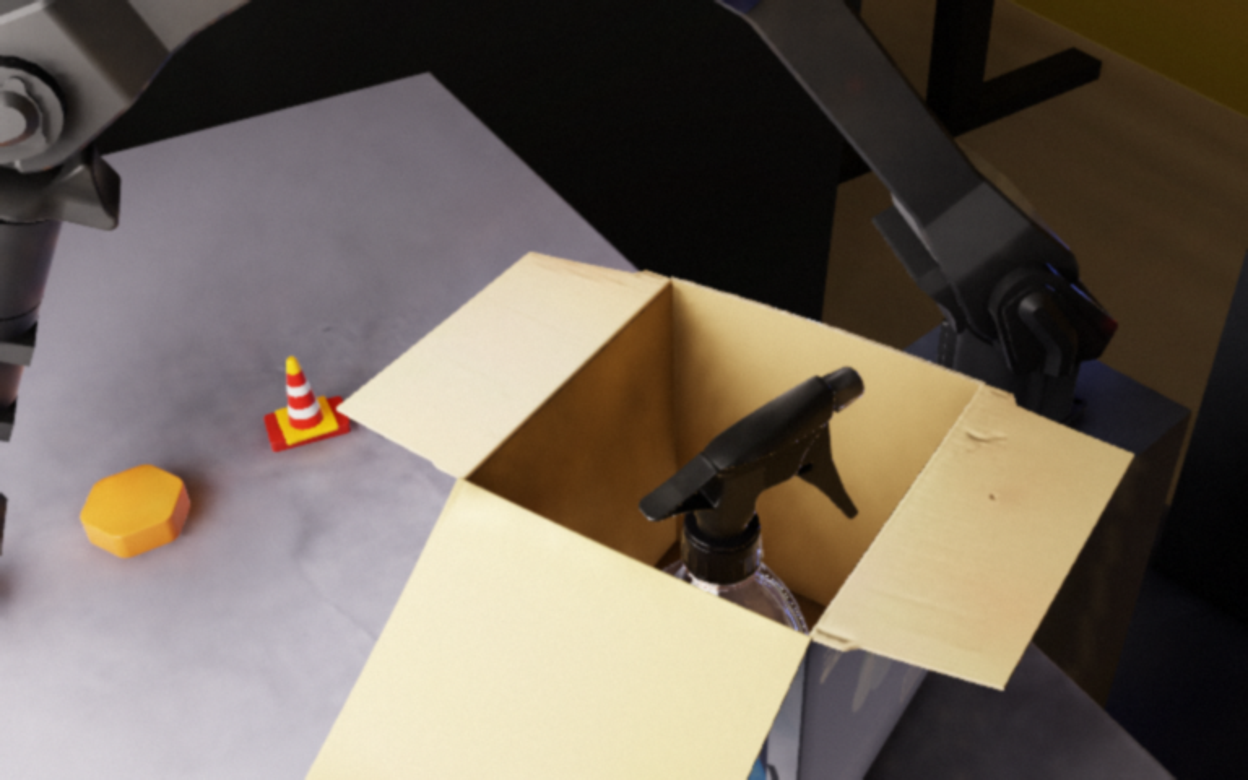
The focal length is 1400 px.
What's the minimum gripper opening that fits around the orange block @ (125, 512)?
Roughly 51 mm.
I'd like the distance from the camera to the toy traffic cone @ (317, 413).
Roughly 749 mm.
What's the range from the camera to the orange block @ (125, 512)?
Roughly 698 mm.
